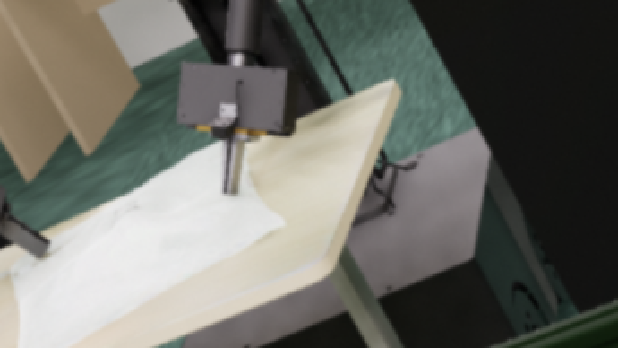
depth order pixel 402,183 vs the white cloth near 172,216 - farther = Pixel 402,183.
pixel 432,318 distance from viewpoint = 2.92 m.
pixel 258,22 distance to camera = 2.58 m.
pixel 131,250 distance from viewpoint = 2.53 m.
